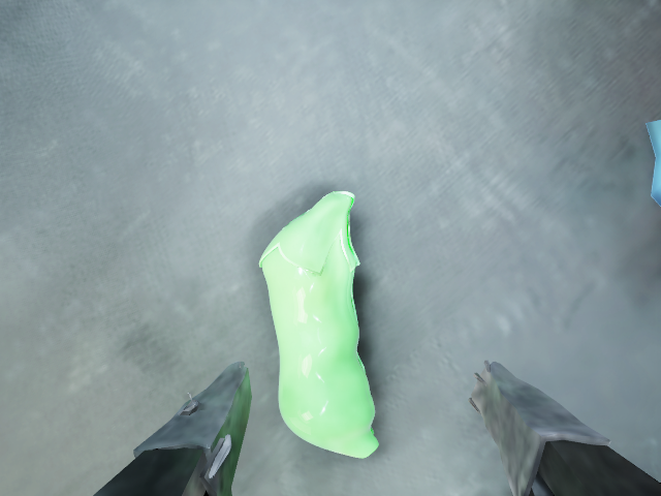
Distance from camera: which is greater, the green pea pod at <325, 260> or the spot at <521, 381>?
the green pea pod at <325, 260>
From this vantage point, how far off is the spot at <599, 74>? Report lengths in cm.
roughly 17.0 centimeters
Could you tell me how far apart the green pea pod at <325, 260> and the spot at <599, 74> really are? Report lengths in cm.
roughly 12.1 centimeters
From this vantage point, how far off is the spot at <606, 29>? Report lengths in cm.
roughly 16.9 centimeters
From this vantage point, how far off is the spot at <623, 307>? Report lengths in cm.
roughly 17.5 centimeters
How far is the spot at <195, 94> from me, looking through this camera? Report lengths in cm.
roughly 17.4 centimeters
